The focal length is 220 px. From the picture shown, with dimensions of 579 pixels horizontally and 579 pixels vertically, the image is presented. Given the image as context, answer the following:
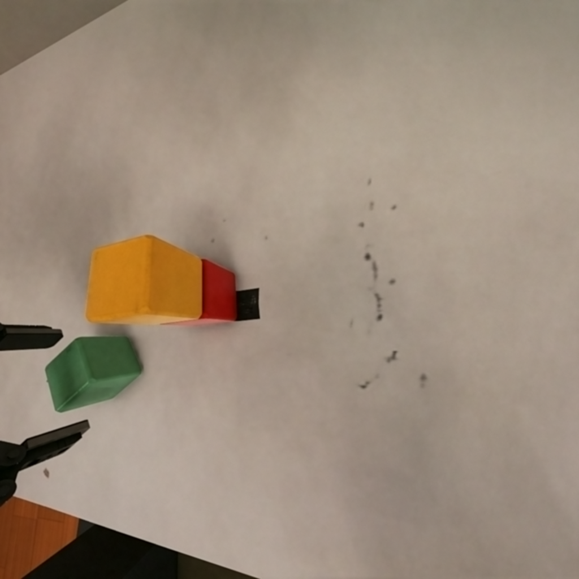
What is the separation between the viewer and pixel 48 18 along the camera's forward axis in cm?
40.7

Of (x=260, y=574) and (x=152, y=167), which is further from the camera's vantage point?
(x=152, y=167)

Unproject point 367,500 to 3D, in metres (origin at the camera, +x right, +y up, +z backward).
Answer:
(0.055, -0.147, -0.152)

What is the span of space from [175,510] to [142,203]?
325 mm

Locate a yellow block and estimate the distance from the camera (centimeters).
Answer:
[117, 285], 12.6 centimeters

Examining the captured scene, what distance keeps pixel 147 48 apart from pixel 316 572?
646 millimetres

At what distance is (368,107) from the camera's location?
0.208 m

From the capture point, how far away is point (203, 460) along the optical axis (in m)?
0.191

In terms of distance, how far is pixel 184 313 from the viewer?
5.66 inches

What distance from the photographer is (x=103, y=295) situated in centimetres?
12.8

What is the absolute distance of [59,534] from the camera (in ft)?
3.722

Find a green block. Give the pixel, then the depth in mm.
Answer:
[78,367], 189 mm

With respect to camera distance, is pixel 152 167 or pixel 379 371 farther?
pixel 152 167

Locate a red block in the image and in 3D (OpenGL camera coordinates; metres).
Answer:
(215, 284), at (-0.061, 0.004, -0.180)

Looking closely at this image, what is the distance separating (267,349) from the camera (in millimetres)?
193

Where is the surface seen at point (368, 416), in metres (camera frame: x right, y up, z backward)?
(0.058, -0.094, -0.161)

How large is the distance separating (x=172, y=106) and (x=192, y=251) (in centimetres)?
21.9

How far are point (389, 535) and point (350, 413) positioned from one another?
0.246 ft

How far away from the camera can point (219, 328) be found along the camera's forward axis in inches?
8.30

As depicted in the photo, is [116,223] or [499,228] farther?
[116,223]
